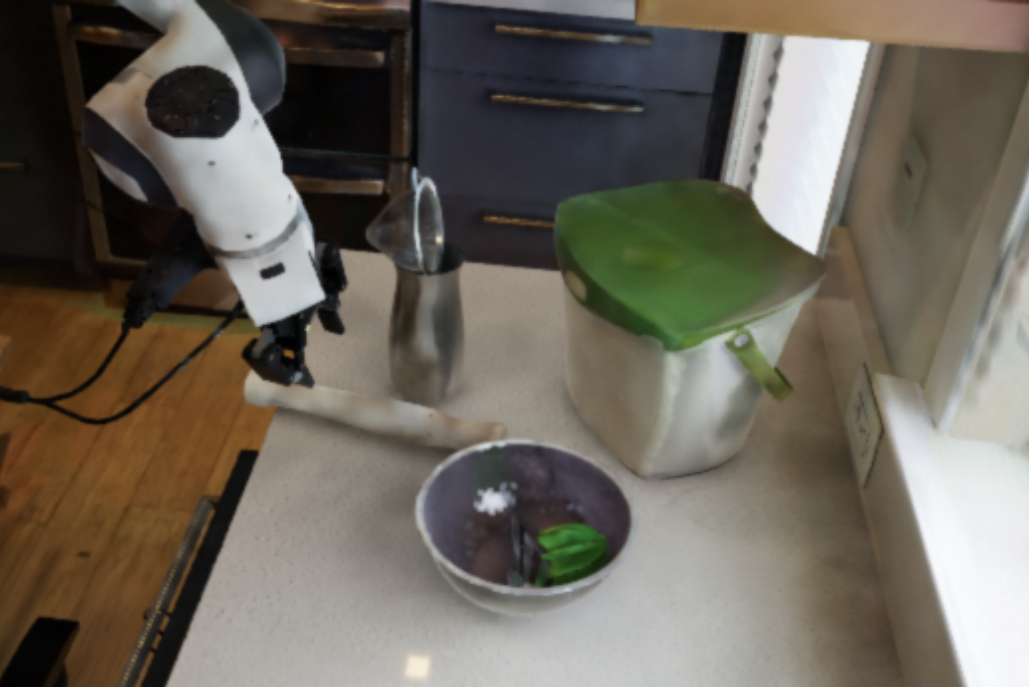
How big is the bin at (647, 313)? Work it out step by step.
Physical size ≈ 30.9 cm
Edge pixels: (682, 179), (710, 469)
Size in the image = √((710 − 682)² + (469 − 179)²) = 291 px
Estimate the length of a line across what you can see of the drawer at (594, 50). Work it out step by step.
Physical size ≈ 64.4 cm
Edge pixels: (420, 34), (718, 62)
Size in the image = √((718 − 420)² + (62 − 34)²) = 299 px
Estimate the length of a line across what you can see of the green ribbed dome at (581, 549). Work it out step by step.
Physical size ≈ 6.1 cm
Edge pixels: (542, 559), (606, 543)
Size in the image = √((606 − 542)² + (559 − 543)²) = 66 px
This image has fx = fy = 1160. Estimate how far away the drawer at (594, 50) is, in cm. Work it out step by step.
Distance from the camera = focal length × physical size ÷ size in the image = 1160 × 64.4 ÷ 299 = 249.8 cm
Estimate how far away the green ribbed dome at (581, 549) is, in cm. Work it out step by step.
Distance from the camera = focal length × physical size ÷ size in the image = 1160 × 6.1 ÷ 66 = 107.2 cm
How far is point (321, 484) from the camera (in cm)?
115.4
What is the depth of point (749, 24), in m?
0.879
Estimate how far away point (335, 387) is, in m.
1.282
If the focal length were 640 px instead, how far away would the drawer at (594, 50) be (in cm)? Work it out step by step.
Distance from the camera = focal length × physical size ÷ size in the image = 640 × 64.4 ÷ 299 = 137.8 cm
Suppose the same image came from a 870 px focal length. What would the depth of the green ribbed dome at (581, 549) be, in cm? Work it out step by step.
Distance from the camera = focal length × physical size ÷ size in the image = 870 × 6.1 ÷ 66 = 80.4 cm
